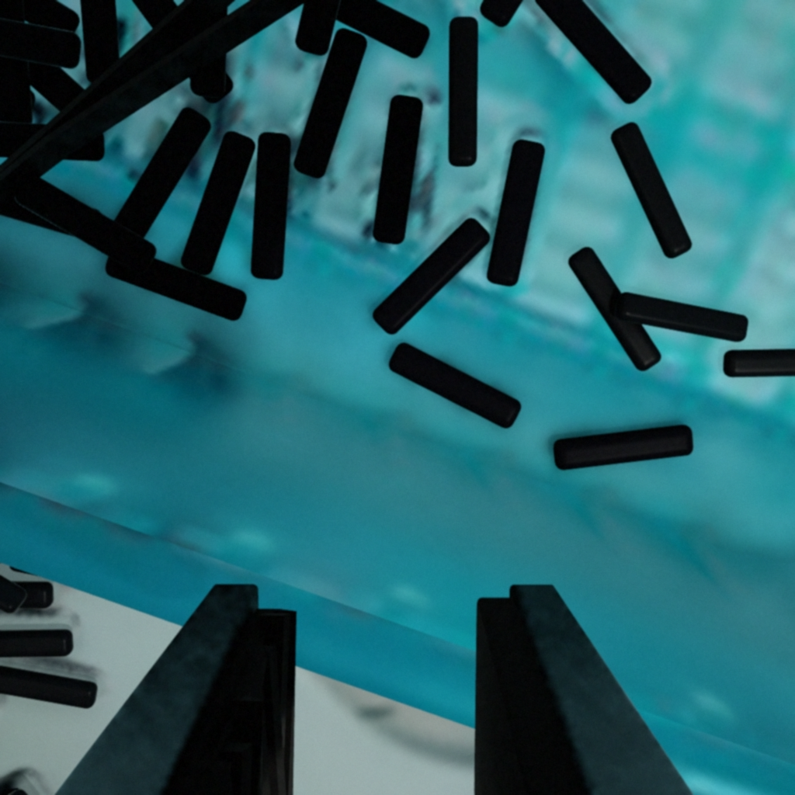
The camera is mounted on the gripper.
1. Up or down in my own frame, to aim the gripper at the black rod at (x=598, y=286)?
up
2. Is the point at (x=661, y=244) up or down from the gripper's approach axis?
up
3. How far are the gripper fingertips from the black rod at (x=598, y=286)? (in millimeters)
101 millimeters
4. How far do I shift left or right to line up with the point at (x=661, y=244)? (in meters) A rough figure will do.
right: 0.05 meters
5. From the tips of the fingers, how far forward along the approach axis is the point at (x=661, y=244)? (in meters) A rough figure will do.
0.09 meters
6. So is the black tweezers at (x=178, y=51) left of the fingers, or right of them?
left
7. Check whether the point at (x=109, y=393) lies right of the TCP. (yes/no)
no
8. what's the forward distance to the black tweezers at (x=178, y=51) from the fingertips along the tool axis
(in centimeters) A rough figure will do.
7 centimeters
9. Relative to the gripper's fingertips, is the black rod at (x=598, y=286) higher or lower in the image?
higher
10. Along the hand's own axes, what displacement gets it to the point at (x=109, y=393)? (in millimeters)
left: 43 millimeters; up: 19 millimeters; forward: 58 millimeters
